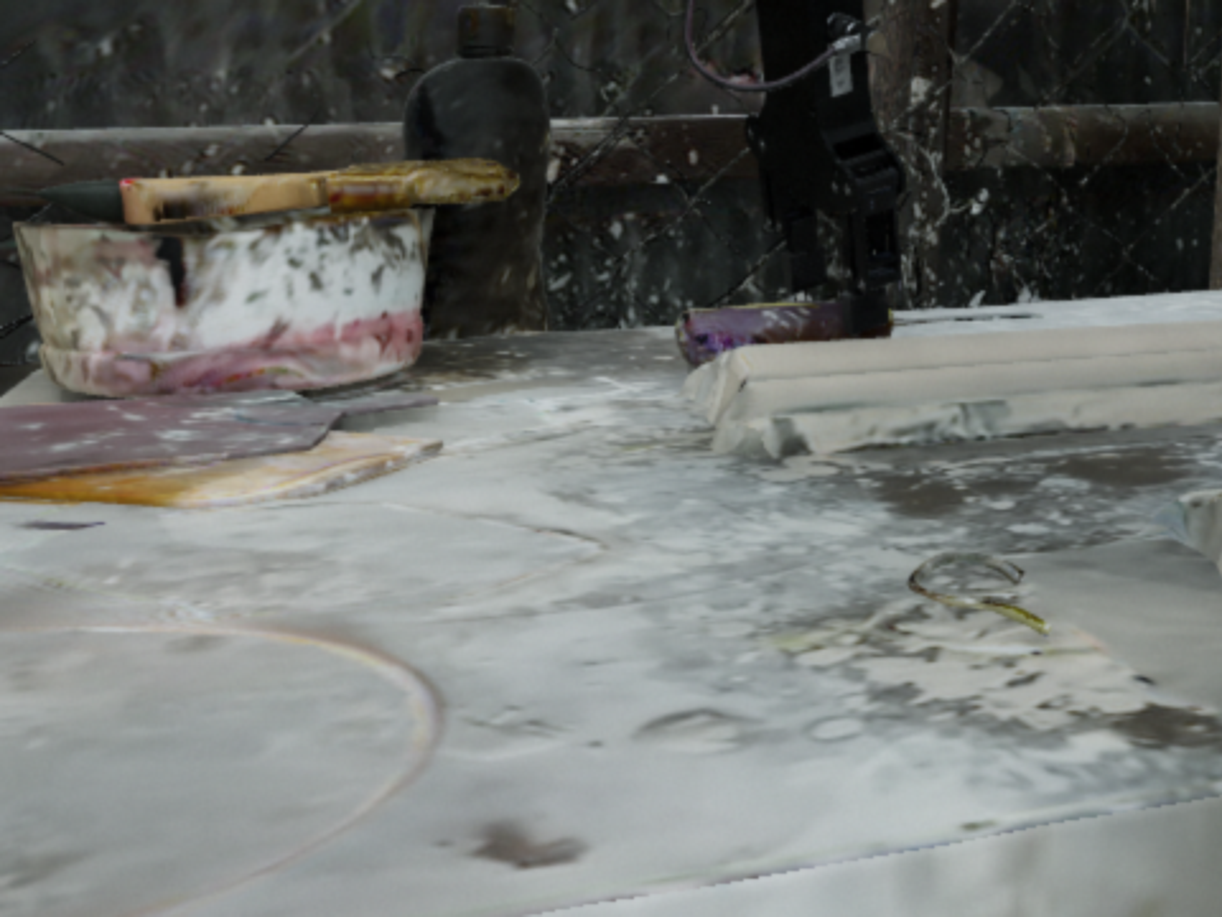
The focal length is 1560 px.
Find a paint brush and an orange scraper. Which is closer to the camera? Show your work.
Paint brush: at (459, 179), depth ≈ 63.3 cm
Orange scraper: at (352, 457), depth ≈ 49.0 cm
Comparison: 49.0 < 63.3
Closer to the camera: orange scraper
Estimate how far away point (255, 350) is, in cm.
59.0
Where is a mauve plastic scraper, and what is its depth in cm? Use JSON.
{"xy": [34, 431], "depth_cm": 51.7}
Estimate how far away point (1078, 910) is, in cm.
25.8
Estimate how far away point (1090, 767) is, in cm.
27.0
